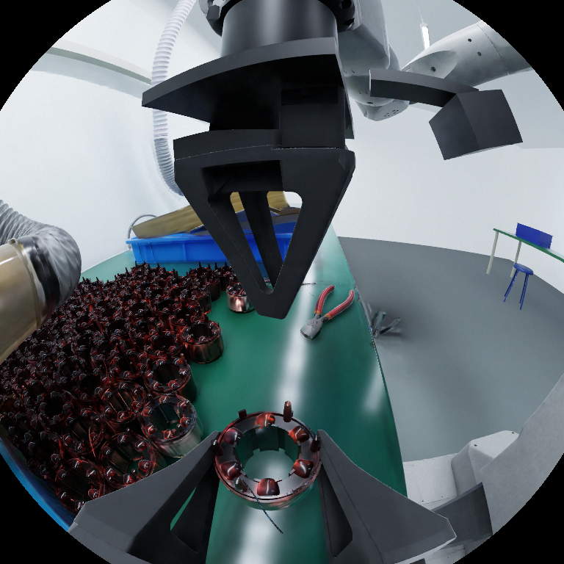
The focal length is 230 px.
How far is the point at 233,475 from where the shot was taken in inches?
2.68

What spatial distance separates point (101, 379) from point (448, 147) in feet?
1.017

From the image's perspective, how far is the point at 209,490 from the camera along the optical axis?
0.216 ft

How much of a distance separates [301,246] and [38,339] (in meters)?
0.376

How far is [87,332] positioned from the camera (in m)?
0.219

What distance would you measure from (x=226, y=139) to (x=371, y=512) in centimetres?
11.5

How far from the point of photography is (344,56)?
122 millimetres

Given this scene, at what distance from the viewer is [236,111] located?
7.6 cm

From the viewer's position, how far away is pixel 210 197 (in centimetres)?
7.9

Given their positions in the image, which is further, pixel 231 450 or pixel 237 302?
pixel 237 302

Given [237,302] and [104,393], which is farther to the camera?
[237,302]

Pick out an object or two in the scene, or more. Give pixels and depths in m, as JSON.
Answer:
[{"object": "white corrugated hose", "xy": [161, 62], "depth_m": 0.453}, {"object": "stator", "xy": [255, 493], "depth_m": 0.063}]

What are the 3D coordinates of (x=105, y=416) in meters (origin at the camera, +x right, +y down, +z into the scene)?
(-0.146, 0.112, 0.124)

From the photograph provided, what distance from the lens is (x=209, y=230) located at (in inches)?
3.51

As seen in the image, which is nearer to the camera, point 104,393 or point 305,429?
point 305,429

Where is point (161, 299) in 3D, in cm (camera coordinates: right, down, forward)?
(-18.5, 2.8, 31.6)

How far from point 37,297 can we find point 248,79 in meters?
0.185

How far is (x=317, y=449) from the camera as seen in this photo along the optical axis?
0.079 metres
